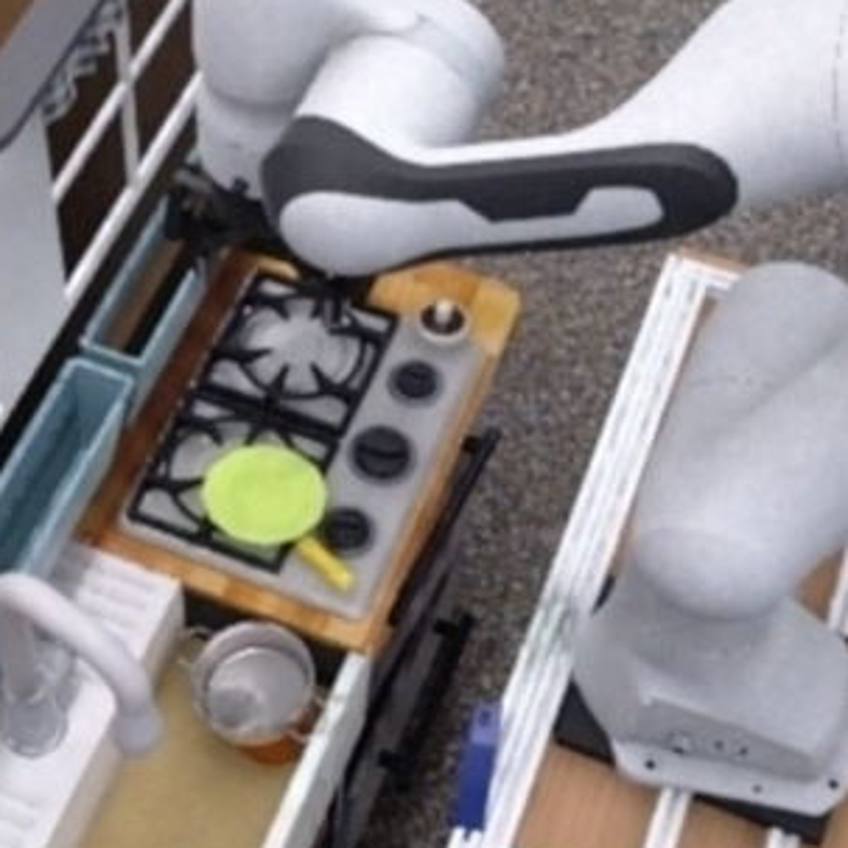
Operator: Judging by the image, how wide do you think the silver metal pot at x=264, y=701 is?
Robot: That'd be about 10 centimeters.
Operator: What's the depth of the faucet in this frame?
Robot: Close to 129 centimeters.
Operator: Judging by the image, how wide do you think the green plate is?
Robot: Roughly 10 centimeters.
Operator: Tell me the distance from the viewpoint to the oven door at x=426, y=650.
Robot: The oven door at x=426, y=650 sits about 202 centimeters away.
